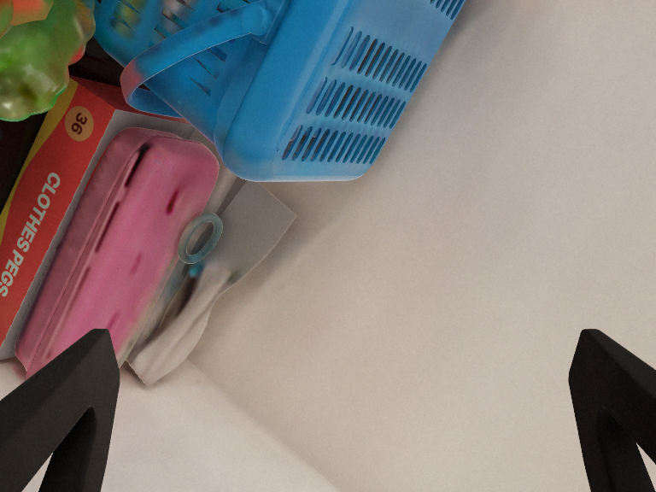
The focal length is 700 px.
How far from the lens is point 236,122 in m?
0.32

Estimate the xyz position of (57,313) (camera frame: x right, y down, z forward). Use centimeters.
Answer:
(-16.1, 4.0, 41.7)

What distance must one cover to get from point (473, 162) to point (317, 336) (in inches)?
6.50

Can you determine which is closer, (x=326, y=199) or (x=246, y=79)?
(x=246, y=79)

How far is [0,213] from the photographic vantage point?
0.43 m

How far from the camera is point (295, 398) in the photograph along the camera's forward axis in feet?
1.69

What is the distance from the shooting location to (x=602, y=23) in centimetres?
39.8

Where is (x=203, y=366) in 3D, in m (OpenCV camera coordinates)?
(-0.097, 0.094, 0.548)

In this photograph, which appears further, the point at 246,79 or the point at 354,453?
the point at 354,453

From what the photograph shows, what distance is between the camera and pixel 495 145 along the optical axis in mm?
432

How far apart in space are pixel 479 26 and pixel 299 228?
18.0 centimetres

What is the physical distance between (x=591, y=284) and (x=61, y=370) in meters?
0.36

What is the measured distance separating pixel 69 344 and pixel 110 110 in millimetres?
142

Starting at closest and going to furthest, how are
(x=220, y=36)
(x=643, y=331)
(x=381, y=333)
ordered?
(x=220, y=36) < (x=643, y=331) < (x=381, y=333)

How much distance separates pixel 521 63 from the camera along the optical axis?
42.0cm

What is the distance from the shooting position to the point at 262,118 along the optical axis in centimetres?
31.2

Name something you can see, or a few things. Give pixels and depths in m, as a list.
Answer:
- grey packet (226, 239): 0.471 m

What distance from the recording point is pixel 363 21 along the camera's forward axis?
0.32 metres
